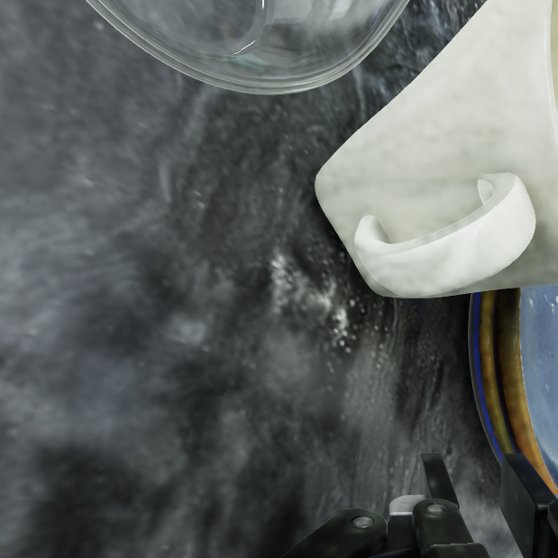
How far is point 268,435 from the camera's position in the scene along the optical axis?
0.176 metres

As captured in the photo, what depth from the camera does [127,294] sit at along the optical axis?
0.164 m

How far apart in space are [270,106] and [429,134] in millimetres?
82

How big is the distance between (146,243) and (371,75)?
0.138m

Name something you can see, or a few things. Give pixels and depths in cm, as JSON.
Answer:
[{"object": "blue plate", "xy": [479, 360], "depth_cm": 21.3}, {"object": "cream mug", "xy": [542, 94], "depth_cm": 10.8}]

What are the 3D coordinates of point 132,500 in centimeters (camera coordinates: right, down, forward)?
(-4.4, 7.1, 15.1)

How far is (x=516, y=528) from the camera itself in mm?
119

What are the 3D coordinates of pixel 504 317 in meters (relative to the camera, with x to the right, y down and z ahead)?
(0.106, 0.018, 0.203)

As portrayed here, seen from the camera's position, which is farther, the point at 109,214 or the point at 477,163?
the point at 109,214

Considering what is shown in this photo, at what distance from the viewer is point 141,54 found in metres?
0.184

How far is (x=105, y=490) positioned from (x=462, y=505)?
0.572ft

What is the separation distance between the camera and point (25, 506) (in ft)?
0.456

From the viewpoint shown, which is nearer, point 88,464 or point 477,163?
point 477,163

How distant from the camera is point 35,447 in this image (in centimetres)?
14.3

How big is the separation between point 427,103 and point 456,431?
6.46 inches

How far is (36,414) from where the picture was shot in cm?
14.6

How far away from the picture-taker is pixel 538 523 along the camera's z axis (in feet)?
0.339
